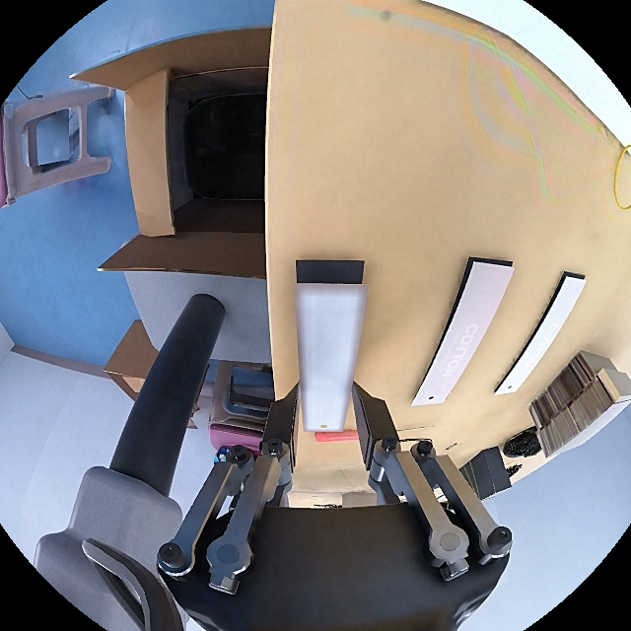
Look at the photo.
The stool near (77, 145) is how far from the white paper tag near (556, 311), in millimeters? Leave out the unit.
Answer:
1128
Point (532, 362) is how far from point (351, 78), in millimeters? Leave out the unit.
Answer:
234
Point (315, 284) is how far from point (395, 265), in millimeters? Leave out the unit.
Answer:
44
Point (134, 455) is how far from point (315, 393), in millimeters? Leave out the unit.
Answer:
421
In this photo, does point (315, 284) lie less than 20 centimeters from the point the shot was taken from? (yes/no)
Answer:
yes
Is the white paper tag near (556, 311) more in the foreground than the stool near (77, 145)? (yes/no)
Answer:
yes
